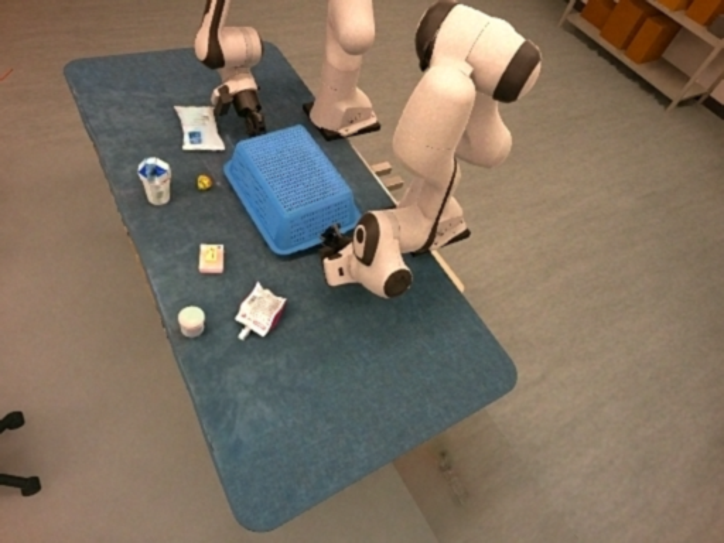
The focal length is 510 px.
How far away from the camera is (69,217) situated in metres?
2.133

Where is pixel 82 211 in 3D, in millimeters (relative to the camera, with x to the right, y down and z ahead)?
(-1185, -255, 2163)

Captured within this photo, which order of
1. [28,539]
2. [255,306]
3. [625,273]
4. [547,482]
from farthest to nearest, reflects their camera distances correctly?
1. [625,273]
2. [547,482]
3. [28,539]
4. [255,306]

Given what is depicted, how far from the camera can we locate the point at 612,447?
79.35 inches

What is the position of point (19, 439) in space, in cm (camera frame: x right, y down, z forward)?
(-107.1, 52.3, 159.2)

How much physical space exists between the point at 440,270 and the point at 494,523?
3.163 feet

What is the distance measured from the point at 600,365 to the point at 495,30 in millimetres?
1845

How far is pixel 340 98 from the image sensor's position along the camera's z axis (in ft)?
5.065

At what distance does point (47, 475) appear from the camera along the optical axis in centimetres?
154.8

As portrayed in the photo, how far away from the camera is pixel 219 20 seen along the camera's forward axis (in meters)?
1.247

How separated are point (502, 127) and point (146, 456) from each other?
1450 mm

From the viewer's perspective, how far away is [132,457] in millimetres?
1629

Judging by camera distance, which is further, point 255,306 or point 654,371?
point 654,371

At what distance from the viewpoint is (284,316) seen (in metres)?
1.197

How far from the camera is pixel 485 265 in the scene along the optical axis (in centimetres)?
247.2

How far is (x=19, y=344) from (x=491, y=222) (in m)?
2.132

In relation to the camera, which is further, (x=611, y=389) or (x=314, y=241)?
(x=611, y=389)

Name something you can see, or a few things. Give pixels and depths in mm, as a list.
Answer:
- white wipes bag (201, 120): 1513 mm
- pale pink box (207, 269): 1210 mm
- white cup (154, 194): 1282 mm
- blue basket (273, 235): 1281 mm
- drink pouch (260, 308): 1154 mm
